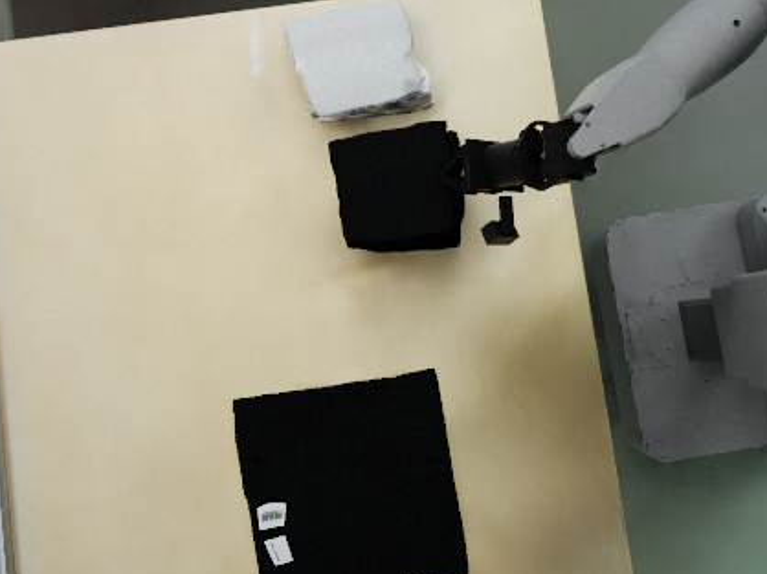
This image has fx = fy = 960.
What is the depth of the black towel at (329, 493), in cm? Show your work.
Actual size ≈ 31.2 cm
Edges: (248, 507), (453, 473)
Apparent size = sqrt((453 - 248)^2 + (507 - 473)^2) = 208 px
Distance from the camera = focal length * actual size / apparent size = 960 * 31.2 / 208 = 144.0 cm
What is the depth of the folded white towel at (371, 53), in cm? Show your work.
Actual size ≈ 17.5 cm
Edges: (299, 70), (412, 44)
Apparent size = sqrt((412 - 299)^2 + (70 - 44)^2) = 116 px
Distance from the camera = focal length * actual size / apparent size = 960 * 17.5 / 116 = 144.8 cm
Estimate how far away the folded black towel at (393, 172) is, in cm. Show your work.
Actual size ≈ 15.4 cm
Edges: (386, 130), (404, 240)
Apparent size = sqrt((404 - 386)^2 + (240 - 130)^2) = 111 px
Distance from the camera = focal length * actual size / apparent size = 960 * 15.4 / 111 = 133.2 cm
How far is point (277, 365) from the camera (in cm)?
146.5
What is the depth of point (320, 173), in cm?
150.0
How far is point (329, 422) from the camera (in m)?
1.453
